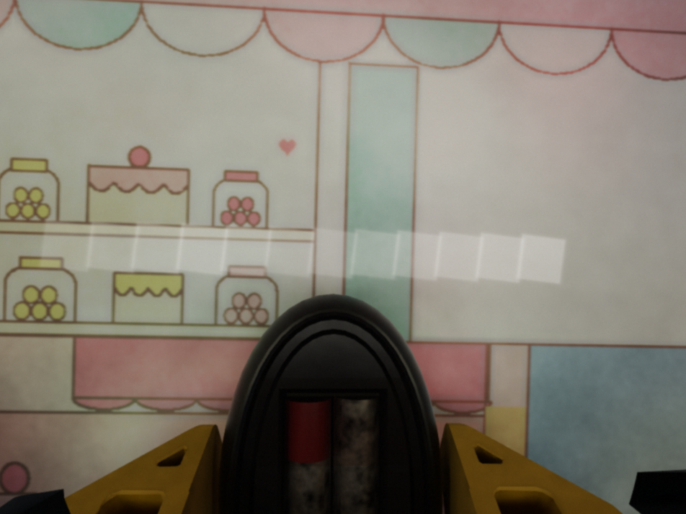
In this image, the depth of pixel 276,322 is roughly 106 millimeters.
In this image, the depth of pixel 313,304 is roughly 104 millimeters.
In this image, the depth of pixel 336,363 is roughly 101 millimeters.
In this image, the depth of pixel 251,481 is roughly 99 millimeters.
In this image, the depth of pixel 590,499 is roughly 85 millimeters.
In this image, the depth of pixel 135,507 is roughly 90 millimeters.
